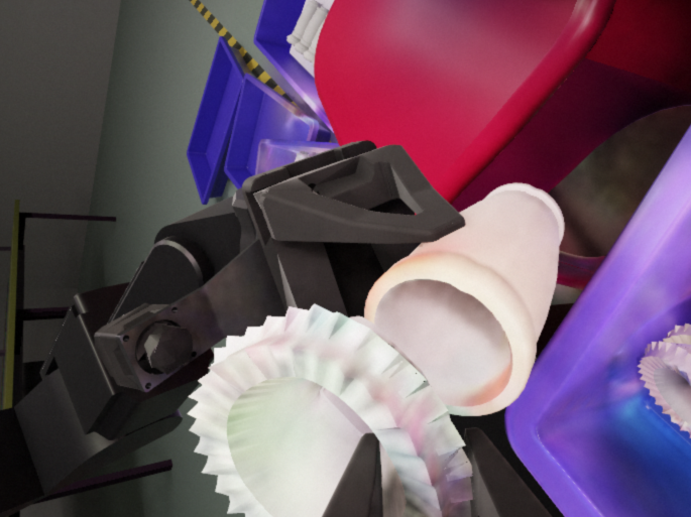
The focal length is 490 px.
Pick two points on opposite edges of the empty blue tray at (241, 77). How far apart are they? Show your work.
Physical size ≈ 67.5 cm
Edges: (199, 198), (234, 48)
Apparent size = √((234 − 199)² + (198 − 48)²) = 154 px
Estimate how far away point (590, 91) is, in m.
0.382
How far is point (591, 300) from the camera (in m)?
0.257
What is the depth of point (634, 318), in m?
0.261
